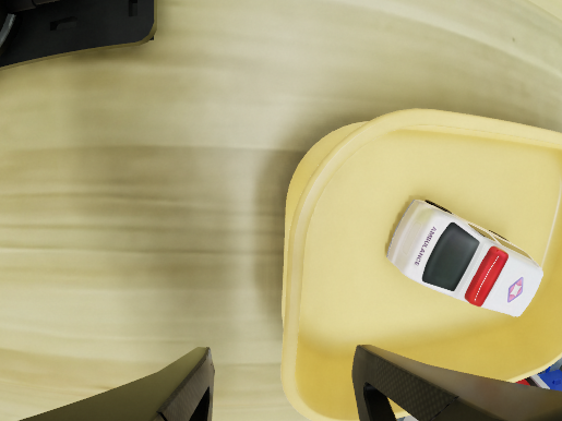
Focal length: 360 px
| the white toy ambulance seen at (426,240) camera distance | 17 cm. |
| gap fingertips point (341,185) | 10 cm. |
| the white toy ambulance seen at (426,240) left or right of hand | Right. |
